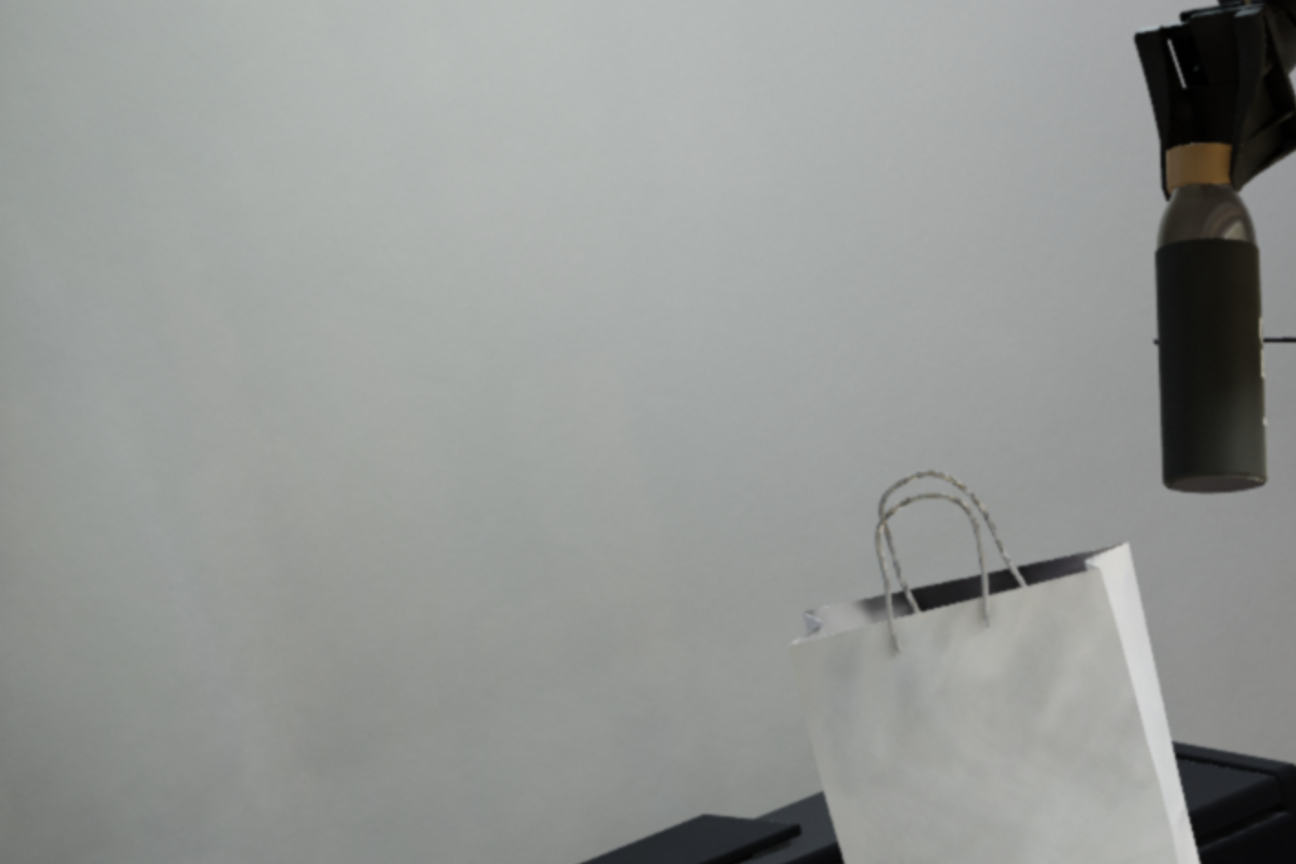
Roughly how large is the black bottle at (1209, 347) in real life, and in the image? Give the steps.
Real span: about 20.9 cm
Opposite edges: (1204, 183), (1215, 492)
Apparent span = sqrt((1215 - 1204)^2 + (492 - 183)^2) = 309 px
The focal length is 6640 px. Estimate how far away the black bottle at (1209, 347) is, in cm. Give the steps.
Depth = focal length * real span / apparent span = 6640 * 20.9 / 309 = 449.1 cm
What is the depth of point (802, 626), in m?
6.219
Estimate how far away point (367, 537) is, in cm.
586.9
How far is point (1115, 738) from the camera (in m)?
4.519
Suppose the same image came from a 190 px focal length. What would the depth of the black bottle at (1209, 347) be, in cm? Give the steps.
Depth = focal length * real span / apparent span = 190 * 20.9 / 309 = 12.9 cm
